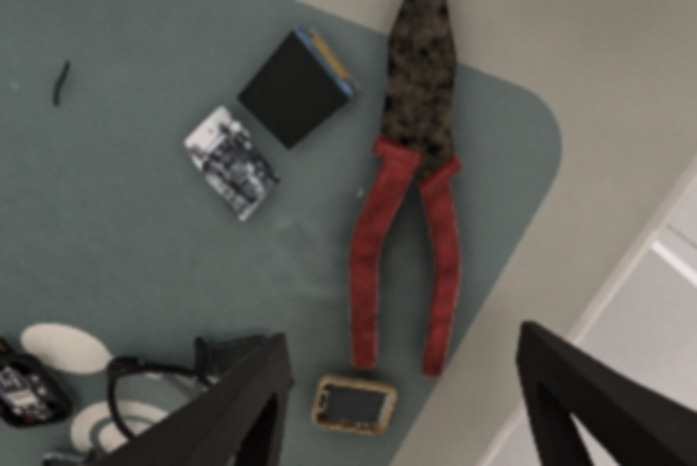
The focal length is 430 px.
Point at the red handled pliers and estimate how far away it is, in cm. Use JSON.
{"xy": [427, 14], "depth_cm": 14.4}
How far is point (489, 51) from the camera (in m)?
0.16
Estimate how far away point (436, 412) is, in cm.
24.7
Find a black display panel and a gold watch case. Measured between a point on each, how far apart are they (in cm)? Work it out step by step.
Black display panel: pixel (273, 92), depth ≈ 16.3 cm
Gold watch case: pixel (351, 409), depth ≈ 23.4 cm
Difference across the image ≈ 15.0 cm
Depth difference = 23.4 - 16.3 = 7.1 cm
Total distance = √(difference across the image² + depth difference²) = √(15.0² + 7.1²) = 16.6 cm
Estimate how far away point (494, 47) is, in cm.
15.9
